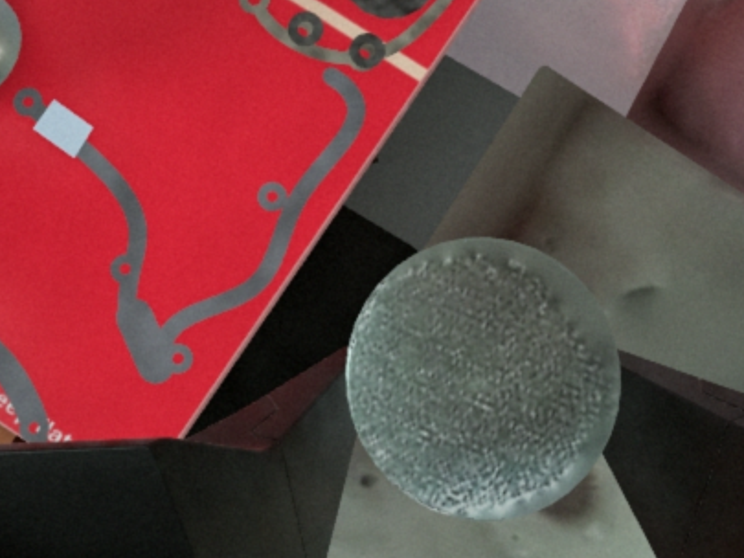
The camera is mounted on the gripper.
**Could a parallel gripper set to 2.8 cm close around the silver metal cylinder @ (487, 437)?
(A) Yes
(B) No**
(B) No

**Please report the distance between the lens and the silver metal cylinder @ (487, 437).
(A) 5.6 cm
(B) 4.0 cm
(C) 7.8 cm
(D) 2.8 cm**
(C) 7.8 cm

